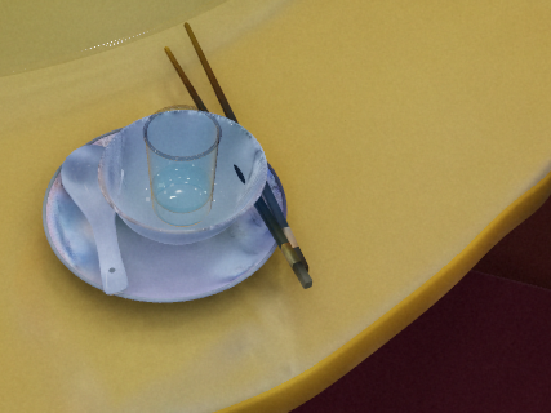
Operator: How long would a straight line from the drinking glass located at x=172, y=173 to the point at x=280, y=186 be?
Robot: 0.093 m
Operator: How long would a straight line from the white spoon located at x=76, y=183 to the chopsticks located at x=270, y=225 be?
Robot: 0.141 m
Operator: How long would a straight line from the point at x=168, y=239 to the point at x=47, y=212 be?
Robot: 0.091 m
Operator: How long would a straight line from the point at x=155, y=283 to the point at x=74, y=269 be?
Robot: 0.054 m
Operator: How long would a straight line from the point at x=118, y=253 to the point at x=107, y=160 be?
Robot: 0.069 m
